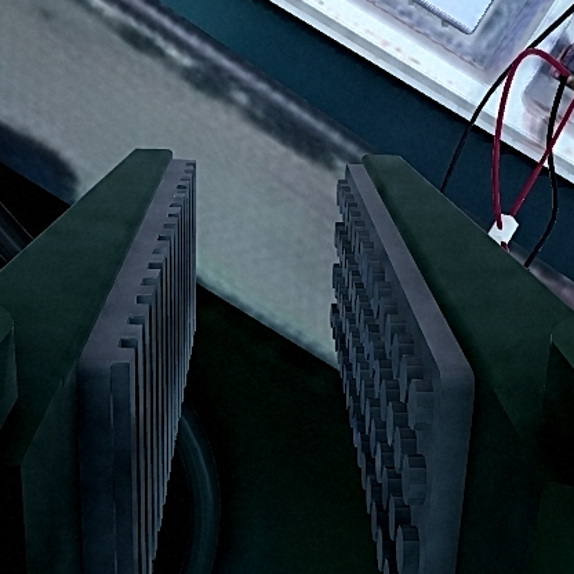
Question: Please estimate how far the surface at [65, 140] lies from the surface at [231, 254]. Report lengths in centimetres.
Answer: About 4.0 centimetres.

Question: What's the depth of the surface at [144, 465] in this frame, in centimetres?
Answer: About 6.7 centimetres.

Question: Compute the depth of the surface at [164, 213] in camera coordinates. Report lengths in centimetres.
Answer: About 9.3 centimetres.

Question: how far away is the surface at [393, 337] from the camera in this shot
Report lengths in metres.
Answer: About 0.069 metres.

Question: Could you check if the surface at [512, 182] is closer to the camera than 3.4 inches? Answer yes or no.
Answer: No.

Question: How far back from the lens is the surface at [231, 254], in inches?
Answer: About 8.0 inches.

